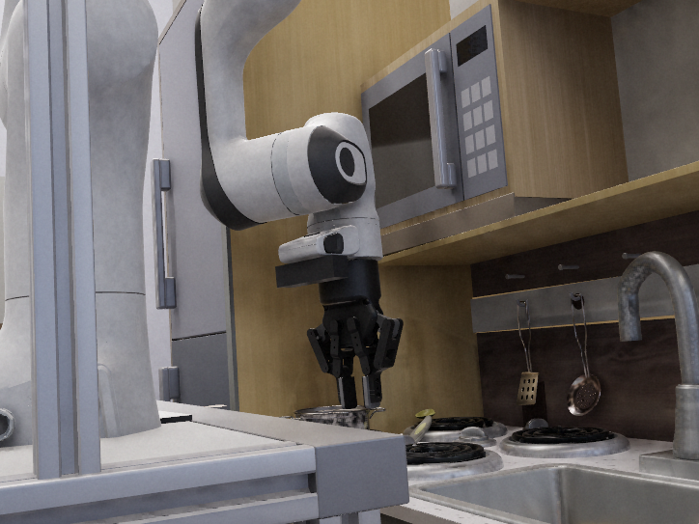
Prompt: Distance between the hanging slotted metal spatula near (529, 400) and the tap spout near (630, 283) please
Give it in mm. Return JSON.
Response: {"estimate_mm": 328}

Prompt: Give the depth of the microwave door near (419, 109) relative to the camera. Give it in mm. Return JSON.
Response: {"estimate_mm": 966}

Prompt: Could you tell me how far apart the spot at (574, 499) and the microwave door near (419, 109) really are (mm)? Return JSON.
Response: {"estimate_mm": 502}

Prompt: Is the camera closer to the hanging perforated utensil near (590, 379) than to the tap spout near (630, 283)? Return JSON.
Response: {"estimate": false}

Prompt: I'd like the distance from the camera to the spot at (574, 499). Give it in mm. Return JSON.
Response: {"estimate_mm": 696}

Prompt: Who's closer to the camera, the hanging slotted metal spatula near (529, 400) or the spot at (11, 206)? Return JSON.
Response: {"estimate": "spot at (11, 206)"}

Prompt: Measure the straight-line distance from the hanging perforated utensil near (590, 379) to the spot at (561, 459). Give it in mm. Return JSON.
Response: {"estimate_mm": 194}

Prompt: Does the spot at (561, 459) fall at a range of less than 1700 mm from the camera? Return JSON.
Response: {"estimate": true}

